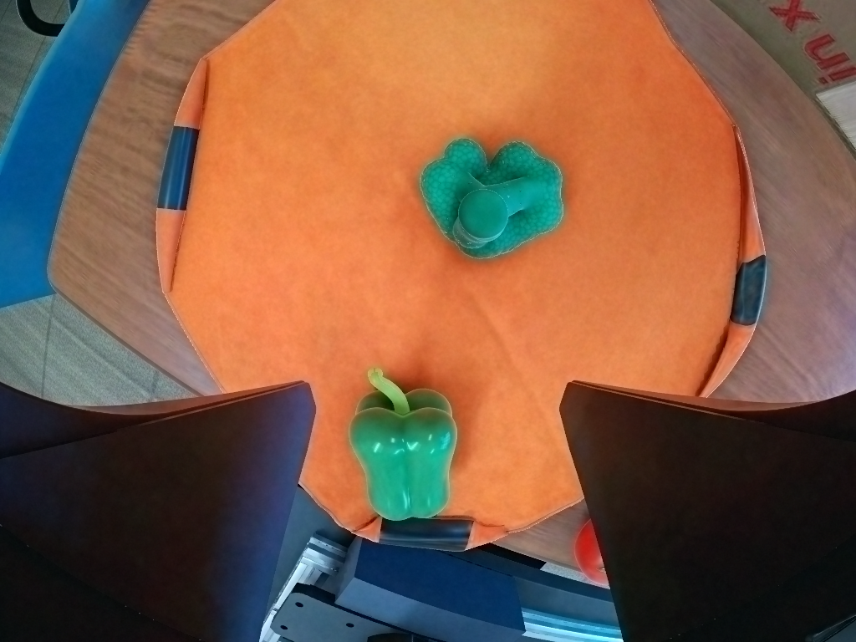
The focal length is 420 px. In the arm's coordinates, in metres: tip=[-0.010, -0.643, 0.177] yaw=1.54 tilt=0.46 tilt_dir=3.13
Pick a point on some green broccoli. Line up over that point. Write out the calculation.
Green broccoli: at (475, 219)
Where the gripper would land: (436, 326)
Offset right in the picture: about 0.012 m
Offset up in the picture: about 0.047 m
Picture right, in the arm's axes = (cos(yaw), sin(yaw)) = (cos(1.54), sin(1.54)) = (0.031, 1.000)
Picture up, in the arm's axes = (-sin(yaw), cos(yaw)) = (-1.000, 0.031)
Move = offset right * picture right + offset up * picture up = 0.012 * (0.031, 1.000) + 0.047 * (-1.000, 0.031) = (-0.047, 0.013) m
Goal = tip + move = (-0.010, -0.643) + (-0.047, 0.013) = (-0.057, -0.630) m
Length of the move = sqrt((-0.047)^2 + 0.013^2) = 0.049 m
Lined up before the move (within 0.02 m)? 0.049 >= 0.02, so no
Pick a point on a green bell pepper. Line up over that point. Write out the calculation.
Green bell pepper: at (399, 481)
Where the gripper would land: (436, 326)
Offset right in the picture: about -0.016 m
Offset up in the picture: about -0.057 m
Picture right, in the arm's axes = (cos(yaw), sin(yaw)) = (cos(1.54), sin(1.54)) = (0.031, 1.000)
Picture up, in the arm's axes = (-sin(yaw), cos(yaw)) = (-1.000, 0.031)
Move = offset right * picture right + offset up * picture up = -0.016 * (0.031, 1.000) + (-0.057) * (-1.000, 0.031) = (0.057, -0.018) m
Goal = tip + move = (-0.010, -0.643) + (0.057, -0.018) = (0.047, -0.661) m
Length of the move = sqrt(0.057^2 + (-0.018)^2) = 0.060 m
Lined up before the move (within 0.02 m)? 0.060 >= 0.02, so no
